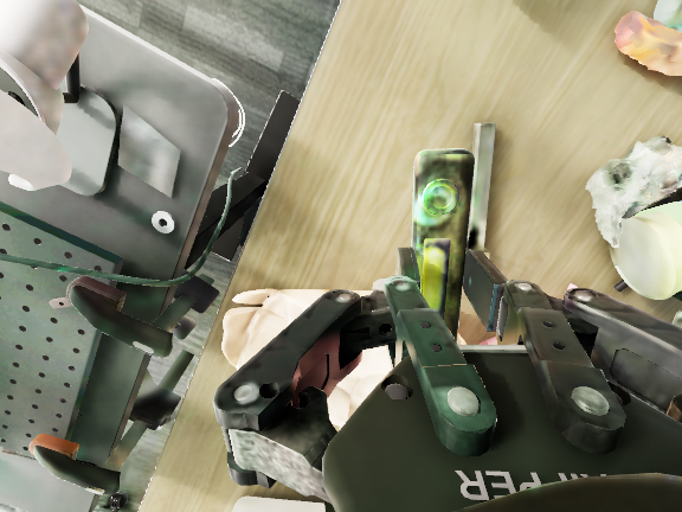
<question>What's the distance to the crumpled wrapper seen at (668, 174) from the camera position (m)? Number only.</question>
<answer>0.252</answer>
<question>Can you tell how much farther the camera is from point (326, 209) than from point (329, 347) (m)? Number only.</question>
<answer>0.199</answer>
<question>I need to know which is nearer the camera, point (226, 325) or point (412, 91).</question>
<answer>point (412, 91)</answer>
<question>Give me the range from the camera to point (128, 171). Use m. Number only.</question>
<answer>0.276</answer>
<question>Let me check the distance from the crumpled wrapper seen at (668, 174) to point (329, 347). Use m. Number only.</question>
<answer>0.305</answer>
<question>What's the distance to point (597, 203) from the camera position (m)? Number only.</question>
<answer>0.286</answer>
